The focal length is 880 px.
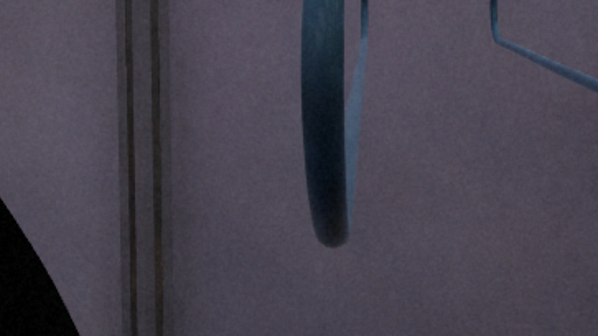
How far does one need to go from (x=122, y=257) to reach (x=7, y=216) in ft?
2.24

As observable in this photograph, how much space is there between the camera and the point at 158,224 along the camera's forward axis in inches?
28.53

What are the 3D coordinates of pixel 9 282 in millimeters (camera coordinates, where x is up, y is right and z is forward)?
(-7, -17, 54)

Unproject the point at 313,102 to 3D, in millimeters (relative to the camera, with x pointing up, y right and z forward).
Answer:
(5, 1, 74)

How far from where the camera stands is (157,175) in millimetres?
723

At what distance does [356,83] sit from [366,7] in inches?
9.09

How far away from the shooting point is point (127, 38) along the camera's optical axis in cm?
71.6

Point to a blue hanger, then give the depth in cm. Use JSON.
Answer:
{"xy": [336, 185], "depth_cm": 7.9}

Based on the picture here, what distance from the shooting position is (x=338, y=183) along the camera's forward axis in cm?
7.9

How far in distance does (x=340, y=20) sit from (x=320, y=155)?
12 millimetres

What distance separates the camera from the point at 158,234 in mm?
725

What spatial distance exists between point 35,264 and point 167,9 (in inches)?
26.69

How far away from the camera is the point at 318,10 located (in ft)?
0.24

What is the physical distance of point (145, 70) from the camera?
0.70 metres

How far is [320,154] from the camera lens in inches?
2.99
